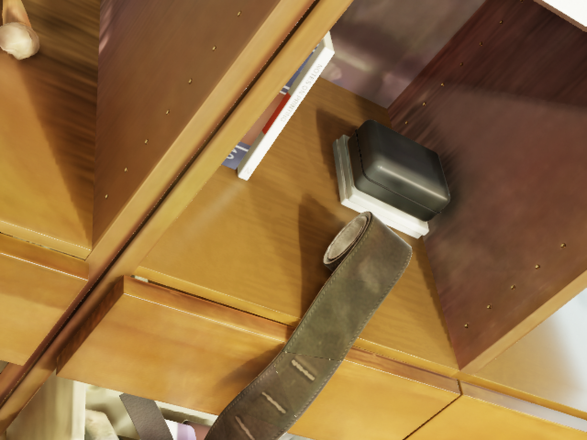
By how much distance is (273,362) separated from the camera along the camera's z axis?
0.806 m

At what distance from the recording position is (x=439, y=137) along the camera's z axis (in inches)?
41.62

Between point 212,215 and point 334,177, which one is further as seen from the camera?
point 334,177

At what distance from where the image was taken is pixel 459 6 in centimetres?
107.1

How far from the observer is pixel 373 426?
93.3cm

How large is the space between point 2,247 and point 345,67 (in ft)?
1.743

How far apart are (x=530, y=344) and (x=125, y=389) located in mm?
432

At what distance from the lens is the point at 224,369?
83.2cm

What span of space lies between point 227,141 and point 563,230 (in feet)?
1.139

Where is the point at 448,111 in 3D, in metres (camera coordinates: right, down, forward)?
(0.169, -0.119, 1.060)

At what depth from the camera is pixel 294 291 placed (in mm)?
843

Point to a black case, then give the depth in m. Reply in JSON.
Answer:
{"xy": [422, 187], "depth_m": 0.967}

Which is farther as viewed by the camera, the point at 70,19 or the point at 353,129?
the point at 353,129

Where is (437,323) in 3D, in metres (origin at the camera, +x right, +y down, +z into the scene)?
(0.140, 0.100, 0.940)

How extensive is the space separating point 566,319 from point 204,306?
1.617 ft

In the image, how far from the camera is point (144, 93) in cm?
74.7

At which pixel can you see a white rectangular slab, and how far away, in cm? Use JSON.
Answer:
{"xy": [379, 208], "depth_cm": 97.5}

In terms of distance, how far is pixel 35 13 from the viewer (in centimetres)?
87.9

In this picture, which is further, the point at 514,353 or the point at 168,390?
the point at 514,353

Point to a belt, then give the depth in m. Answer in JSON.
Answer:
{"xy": [366, 239], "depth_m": 0.844}
